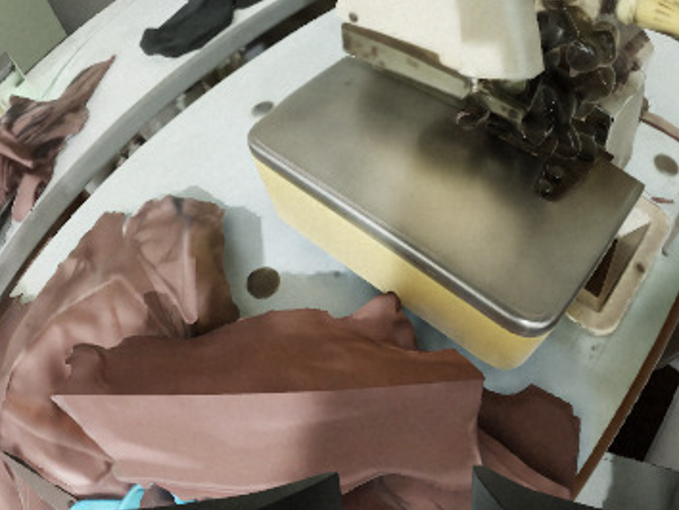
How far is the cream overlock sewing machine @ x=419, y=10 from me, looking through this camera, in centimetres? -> Estimated at 17.6 centimetres.
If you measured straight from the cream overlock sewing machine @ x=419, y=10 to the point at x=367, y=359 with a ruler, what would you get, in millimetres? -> Around 167 millimetres.
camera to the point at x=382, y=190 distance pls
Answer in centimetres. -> 21.2 centimetres or so.
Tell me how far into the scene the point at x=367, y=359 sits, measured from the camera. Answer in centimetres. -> That's 20.6 centimetres.
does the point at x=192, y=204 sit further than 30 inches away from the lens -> no
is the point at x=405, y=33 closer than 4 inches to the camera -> no
